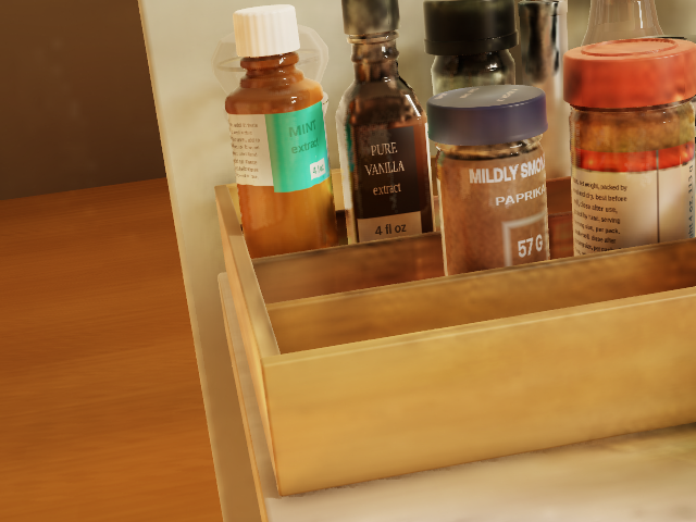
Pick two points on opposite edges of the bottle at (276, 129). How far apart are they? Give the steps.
Real span ≈ 4.4 cm
Edges: (230, 136), (324, 122)
Apparent span = sqrt((324 - 230)^2 + (136 - 122)^2) = 95 px
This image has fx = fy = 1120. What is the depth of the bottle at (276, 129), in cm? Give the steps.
Depth = focal length * real span / apparent span = 1120 * 4.4 / 95 = 51.9 cm
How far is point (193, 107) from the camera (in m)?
0.621
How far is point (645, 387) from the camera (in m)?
0.406
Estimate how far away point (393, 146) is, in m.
0.519
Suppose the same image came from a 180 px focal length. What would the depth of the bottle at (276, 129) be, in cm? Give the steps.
Depth = focal length * real span / apparent span = 180 * 4.4 / 95 = 8.3 cm
